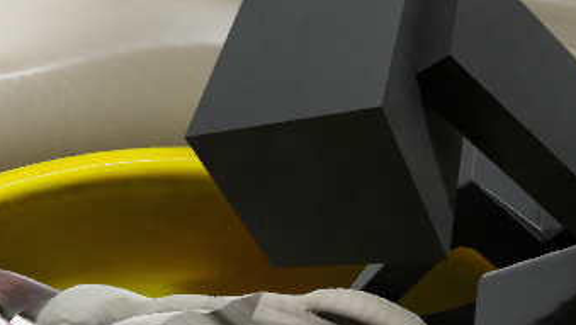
Going straight from the surface at x=406, y=211 to the surface at x=570, y=285 covers 0.06 metres.
In the depth comparison of the surface at x=525, y=196 and the surface at x=570, y=285, the closer one is the surface at x=570, y=285.
Relative to the camera, the surface at x=70, y=293 is deeper than the surface at x=406, y=211 by 0.11 metres.
From the viewpoint, the surface at x=131, y=171 is farther than the surface at x=480, y=228 by approximately 0.11 metres.
